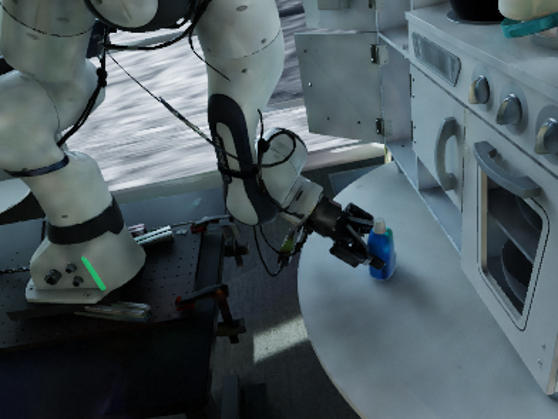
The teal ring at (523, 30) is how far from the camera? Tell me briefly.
The camera is 50.7 centimetres from the teal ring at (523, 30).
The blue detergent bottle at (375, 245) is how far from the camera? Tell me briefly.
The camera is 84.7 centimetres from the blue detergent bottle at (375, 245).
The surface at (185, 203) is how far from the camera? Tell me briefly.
The camera is 112.7 centimetres from the surface at (185, 203).
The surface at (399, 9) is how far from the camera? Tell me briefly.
The camera is 101.6 centimetres from the surface at (399, 9).
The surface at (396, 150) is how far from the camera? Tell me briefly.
The camera is 115.7 centimetres from the surface at (396, 150).
